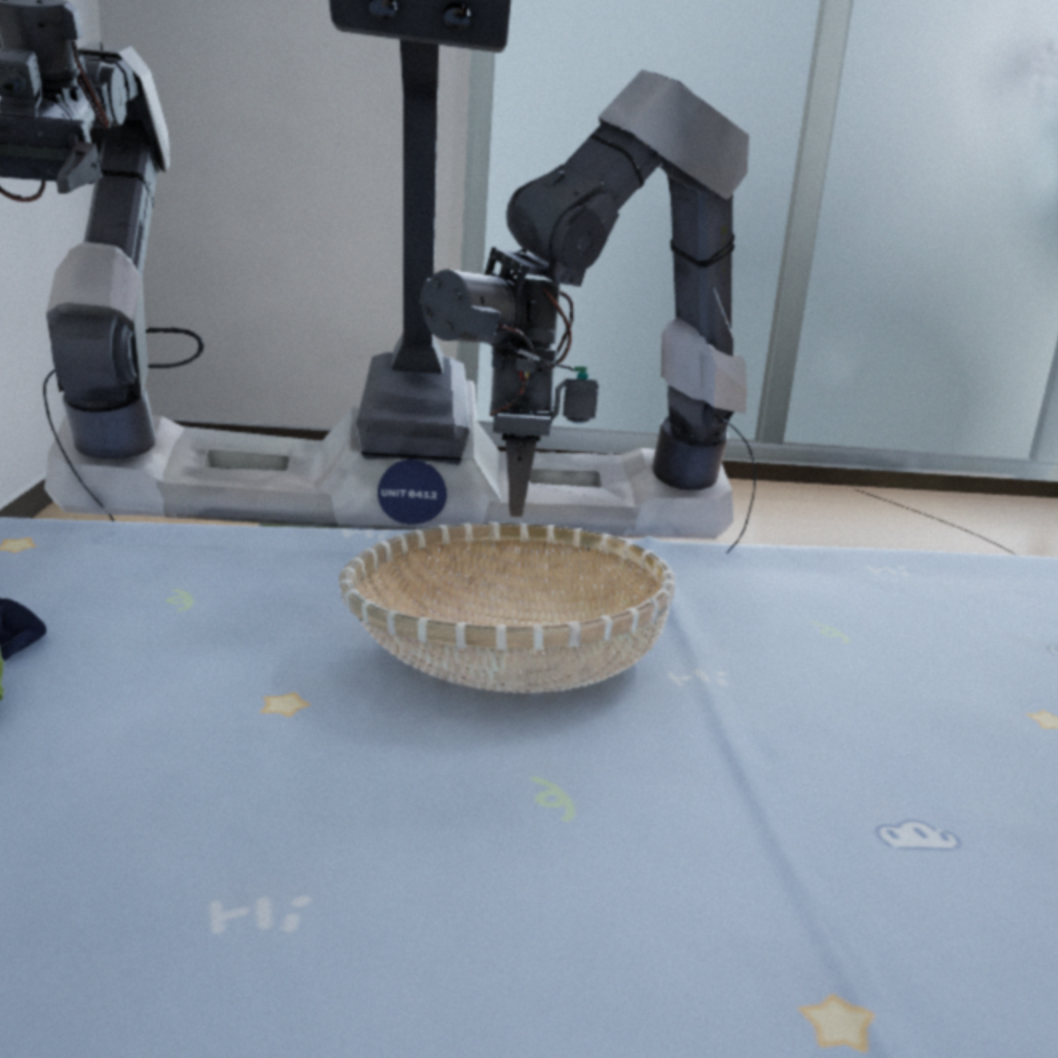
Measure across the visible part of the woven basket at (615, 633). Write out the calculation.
Physical size: about 24.5 cm
Opposite edges: (342, 600), (667, 614)
Size in the image = sqrt((667 - 342)^2 + (614 - 600)^2) = 325 px
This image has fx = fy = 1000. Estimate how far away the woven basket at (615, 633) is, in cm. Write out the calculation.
Distance from the camera = focal length * physical size / size in the image = 1000 * 24.5 / 325 = 75.4 cm
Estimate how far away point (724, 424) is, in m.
1.209
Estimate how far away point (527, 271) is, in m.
0.845
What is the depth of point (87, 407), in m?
1.067
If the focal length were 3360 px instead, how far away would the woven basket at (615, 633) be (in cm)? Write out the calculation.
Distance from the camera = focal length * physical size / size in the image = 3360 * 24.5 / 325 = 253.3 cm
